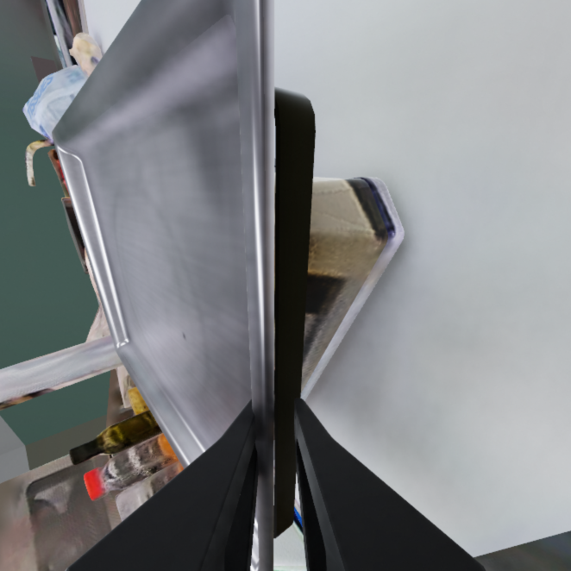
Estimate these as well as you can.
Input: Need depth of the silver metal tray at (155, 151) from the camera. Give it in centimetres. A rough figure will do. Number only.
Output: 15
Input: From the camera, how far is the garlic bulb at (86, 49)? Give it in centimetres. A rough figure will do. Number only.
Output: 50
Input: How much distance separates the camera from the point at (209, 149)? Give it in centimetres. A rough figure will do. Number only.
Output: 11
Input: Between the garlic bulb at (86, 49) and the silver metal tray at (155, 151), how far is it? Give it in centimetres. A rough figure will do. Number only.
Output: 50
